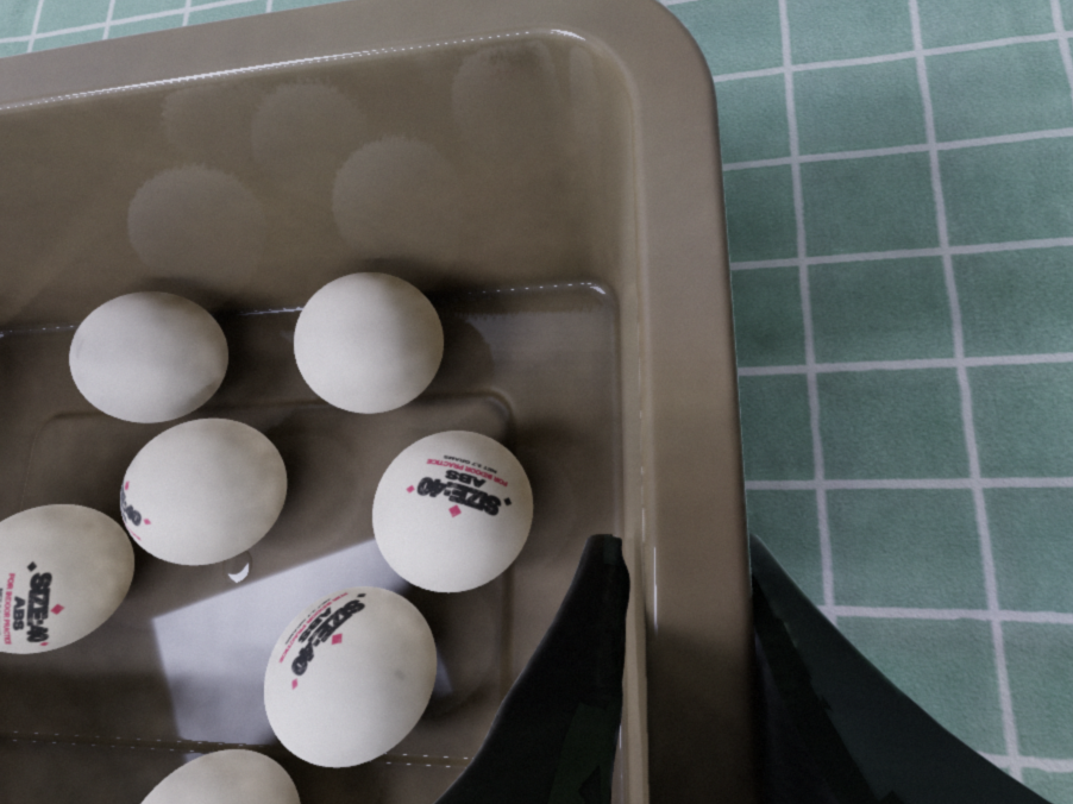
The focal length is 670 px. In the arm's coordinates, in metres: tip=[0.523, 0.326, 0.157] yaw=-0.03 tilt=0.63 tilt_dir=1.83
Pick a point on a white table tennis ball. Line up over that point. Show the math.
White table tennis ball: pixel (369, 362)
Spot straight below the gripper: (714, 541)
Gap right in the picture ≈ -0.082 m
Gap up in the picture ≈ 0.048 m
Picture right, in the arm's axes = (cos(yaw), sin(yaw)) = (cos(-0.03), sin(-0.03)) = (1.000, -0.030)
Picture up, in the arm's axes = (-sin(yaw), cos(yaw)) = (0.030, 1.000)
Move = gap right · picture right + gap up · picture up = -0.082 · (1.000, -0.030) + 0.048 · (0.030, 1.000) = (-0.081, 0.050) m
New position = tip + move = (0.523, 0.326) + (-0.081, 0.050) = (0.442, 0.376) m
Distance to move = √((-0.081)² + 0.050²) = 0.095 m
Lined up before moving (within 0.02 m)? 0.095 ≥ 0.02, so no
